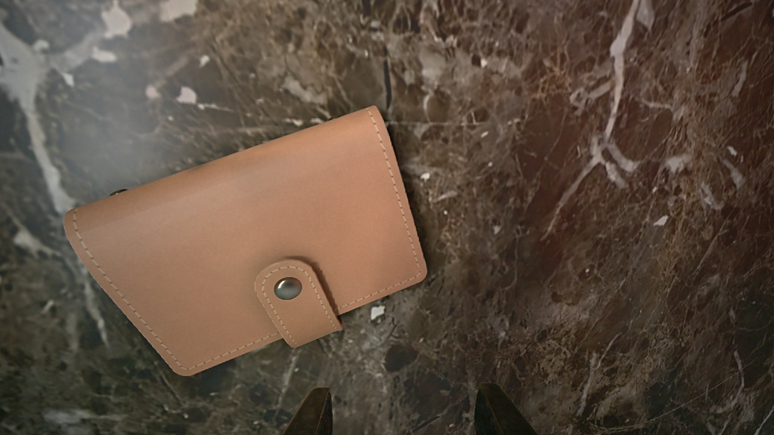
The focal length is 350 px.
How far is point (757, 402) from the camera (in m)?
0.263
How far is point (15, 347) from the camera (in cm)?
13.2
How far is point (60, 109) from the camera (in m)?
0.113
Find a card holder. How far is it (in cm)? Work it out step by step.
Location: (288, 251)
Endpoints: (113, 300), (408, 200)
Size in the image = √((408 - 113)² + (300 - 200)²) = 311 px
Actual size ≈ 10.5 cm
Depth = focal length × actual size / size in the image = 350 × 10.5 / 311 = 11.8 cm
